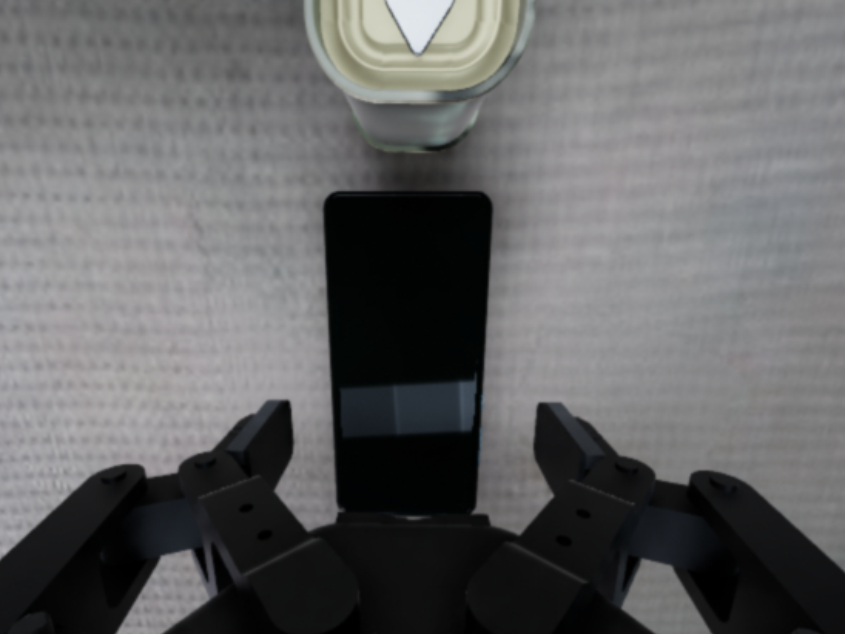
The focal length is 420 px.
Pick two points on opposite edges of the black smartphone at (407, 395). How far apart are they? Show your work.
Physical size ≈ 16.1 cm
Edge pixels: (407, 191), (407, 516)
Apparent size = 516 - 191 = 325 px
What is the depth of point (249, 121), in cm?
19.9
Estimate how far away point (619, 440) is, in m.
0.239
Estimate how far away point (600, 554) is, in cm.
6.6
